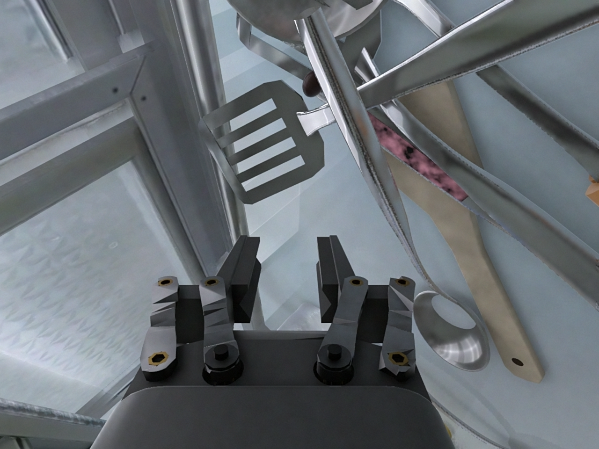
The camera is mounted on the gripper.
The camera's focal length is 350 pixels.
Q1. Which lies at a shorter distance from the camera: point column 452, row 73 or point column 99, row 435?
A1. point column 99, row 435

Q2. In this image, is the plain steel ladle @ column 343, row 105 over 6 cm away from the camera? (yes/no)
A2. yes

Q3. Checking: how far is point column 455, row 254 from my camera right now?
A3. 25.9 cm

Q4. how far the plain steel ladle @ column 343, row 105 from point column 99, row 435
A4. 14.1 cm

